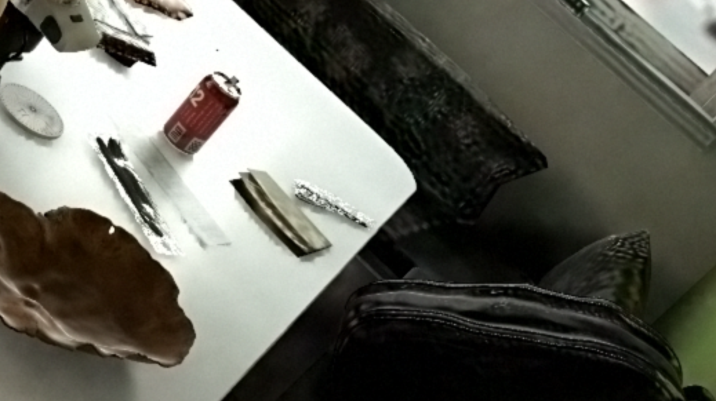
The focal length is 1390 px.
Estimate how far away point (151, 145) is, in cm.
202.4
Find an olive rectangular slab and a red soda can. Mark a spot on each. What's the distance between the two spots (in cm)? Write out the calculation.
Olive rectangular slab: at (265, 199), depth ~ 212.3 cm
Red soda can: at (204, 97), depth ~ 203.8 cm
Gap in the image plane ~ 18.0 cm
Depth gap = 212.3 - 203.8 = 8.5 cm
Total distance = sqrt(gap in the image plane**2 + depth gap**2) = sqrt(18.0**2 + 8.5**2) = 19.9 cm
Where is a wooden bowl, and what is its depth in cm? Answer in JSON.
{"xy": [105, 292], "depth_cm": 160.4}
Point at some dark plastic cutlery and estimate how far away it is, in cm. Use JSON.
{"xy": [142, 206], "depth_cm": 184.0}
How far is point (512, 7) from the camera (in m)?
3.356
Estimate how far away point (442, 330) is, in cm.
216.6
